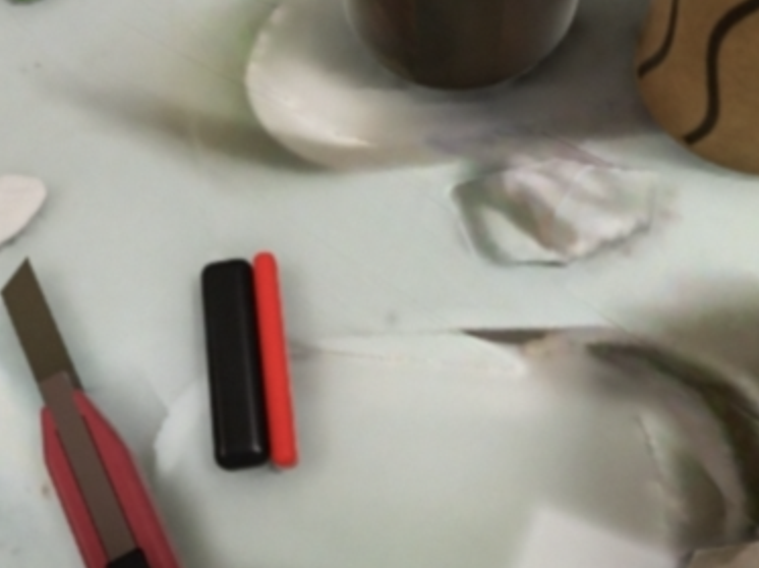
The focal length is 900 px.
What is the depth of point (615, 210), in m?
0.23
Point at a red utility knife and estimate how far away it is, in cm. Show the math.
Position in the image: (127, 538)
Endpoints: (82, 559), (166, 522)
Span in the image = sqrt((166 - 82)**2 + (559 - 522)**2) = 92 px
Real span ~ 2.0 cm
Distance = focal length * real span / span in the image = 900 * 2.0 / 92 = 19.6 cm
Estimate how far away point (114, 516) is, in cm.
20.4
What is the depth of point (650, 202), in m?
0.23
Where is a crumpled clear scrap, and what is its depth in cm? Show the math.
Position in the image: (548, 198)
Endpoints: (456, 207), (652, 213)
Span in the image = sqrt((652 - 456)**2 + (213 - 207)**2) = 196 px
Real span ~ 5.0 cm
Distance = focal length * real span / span in the image = 900 * 5.0 / 196 = 23.0 cm
